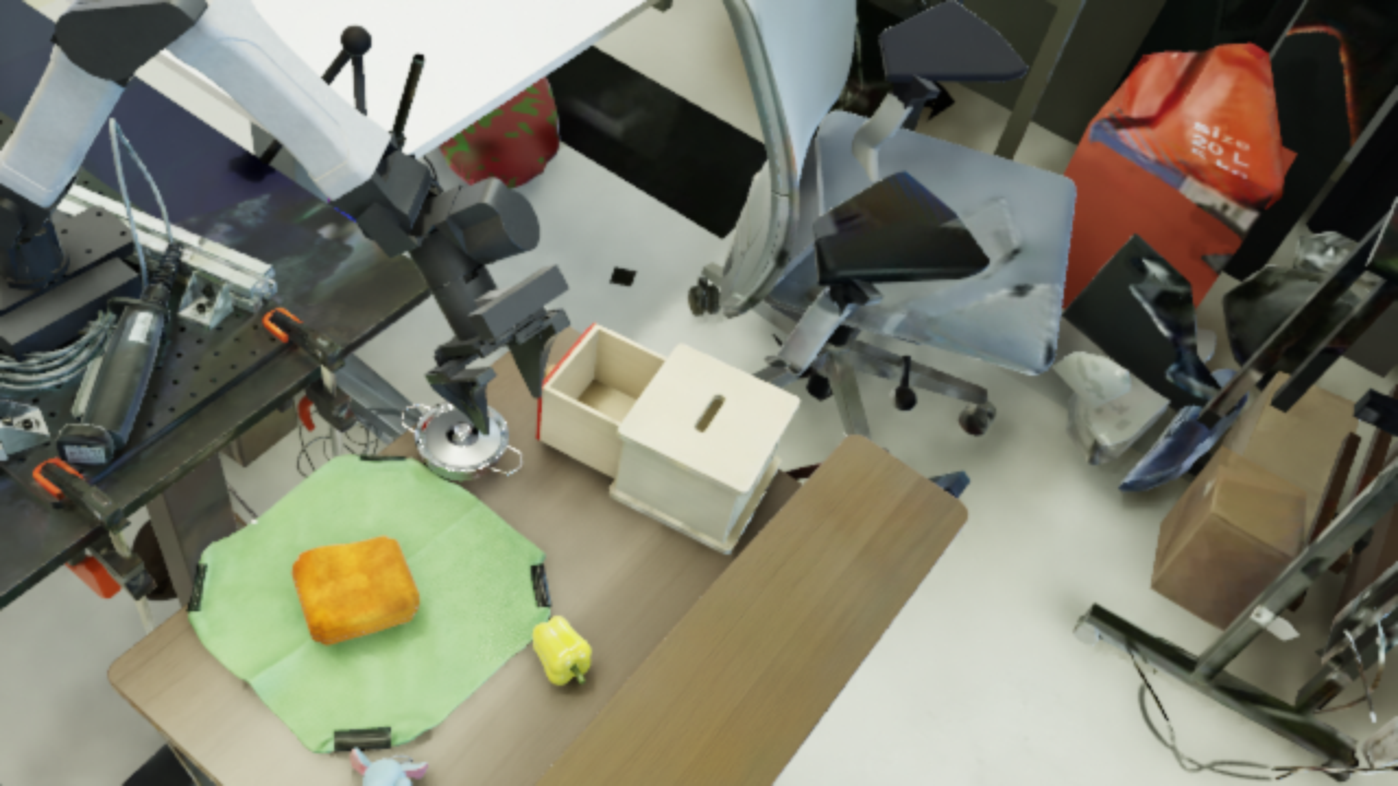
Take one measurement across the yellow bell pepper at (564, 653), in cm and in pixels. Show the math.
Actual size ≈ 5.9 cm
Edge pixels: (549, 620), (575, 676)
Size in pixels = sqrt((575 - 549)^2 + (676 - 620)^2) = 62 px
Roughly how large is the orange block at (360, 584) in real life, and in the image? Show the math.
Actual size ≈ 10.3 cm
Edge pixels: (301, 603), (410, 570)
Size in pixels = sqrt((410 - 301)^2 + (603 - 570)^2) = 114 px
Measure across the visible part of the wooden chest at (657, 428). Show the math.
Actual size ≈ 18.2 cm
Edge pixels: (621, 501), (696, 351)
Size in pixels = sqrt((696 - 621)^2 + (501 - 351)^2) = 168 px
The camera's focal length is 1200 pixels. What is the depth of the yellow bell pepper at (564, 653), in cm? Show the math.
Depth = focal length * actual size / size in pixels = 1200 * 5.9 / 62 = 114.2 cm
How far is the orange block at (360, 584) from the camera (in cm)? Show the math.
Depth = focal length * actual size / size in pixels = 1200 * 10.3 / 114 = 108.4 cm
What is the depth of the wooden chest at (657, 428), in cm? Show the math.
Depth = focal length * actual size / size in pixels = 1200 * 18.2 / 168 = 130.0 cm
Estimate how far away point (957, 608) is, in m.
2.113
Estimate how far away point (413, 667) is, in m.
1.139
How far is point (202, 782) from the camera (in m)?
1.130
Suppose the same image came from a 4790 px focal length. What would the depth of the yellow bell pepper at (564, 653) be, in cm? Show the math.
Depth = focal length * actual size / size in pixels = 4790 * 5.9 / 62 = 455.8 cm
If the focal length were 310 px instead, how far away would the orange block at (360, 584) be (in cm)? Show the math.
Depth = focal length * actual size / size in pixels = 310 * 10.3 / 114 = 28.0 cm
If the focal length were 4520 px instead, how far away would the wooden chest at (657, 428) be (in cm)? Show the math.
Depth = focal length * actual size / size in pixels = 4520 * 18.2 / 168 = 489.7 cm
